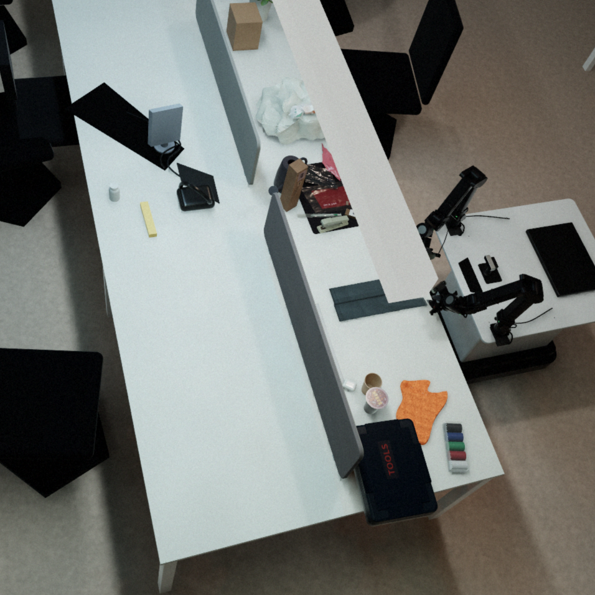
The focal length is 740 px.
Which has the larger depth value, the laptop @ (573, 274) or the dark cup @ (381, 399)?
the laptop

What's the distance from my viewpoint to the spot at pixel (88, 168)? Answer in metres.
3.39 m

The tool case @ (395, 471) vs the carton @ (248, 18): is the first one nearer the camera?
yep

Which of these two is further from the camera: the spot at pixel (407, 461), the spot at pixel (480, 281)?
the spot at pixel (480, 281)

Quick one: depth of the orange cloth @ (427, 411)? Answer in metres.
3.08 m

Give the depth of the spot at pixel (472, 242) relative to the camera. Answer in metres.
3.57 m

Could you figure out which of the spot at pixel (496, 285) and the spot at pixel (281, 519) is farther away?
the spot at pixel (496, 285)

The laptop @ (573, 274) to the carton @ (248, 18), how far? Answer in metres.
2.07 m

